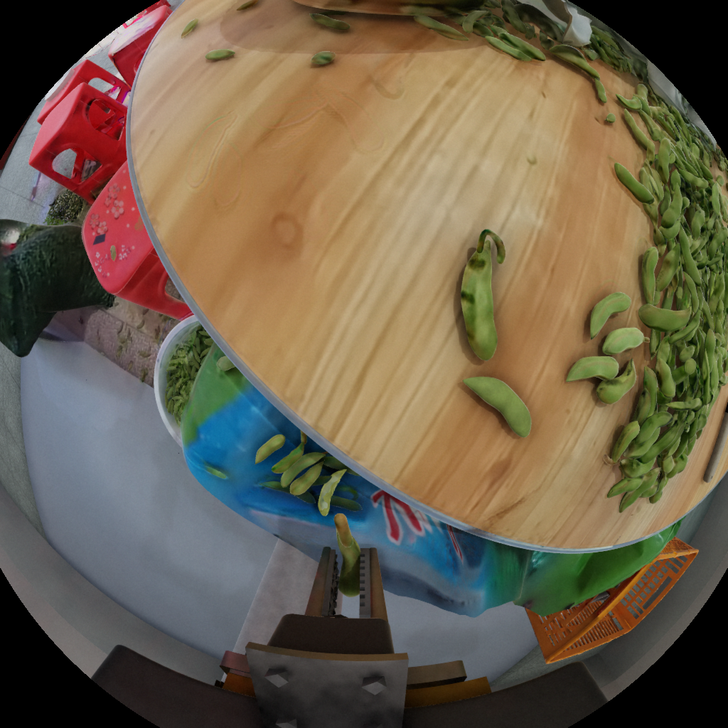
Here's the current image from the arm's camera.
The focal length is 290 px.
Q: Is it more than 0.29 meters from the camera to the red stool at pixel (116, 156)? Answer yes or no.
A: Yes
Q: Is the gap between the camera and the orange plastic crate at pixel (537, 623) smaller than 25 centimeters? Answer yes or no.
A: No
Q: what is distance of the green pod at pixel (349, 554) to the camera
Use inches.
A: 4.2
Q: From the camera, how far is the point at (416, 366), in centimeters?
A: 12.8
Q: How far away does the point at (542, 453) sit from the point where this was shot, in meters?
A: 0.133
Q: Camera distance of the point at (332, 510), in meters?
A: 0.243
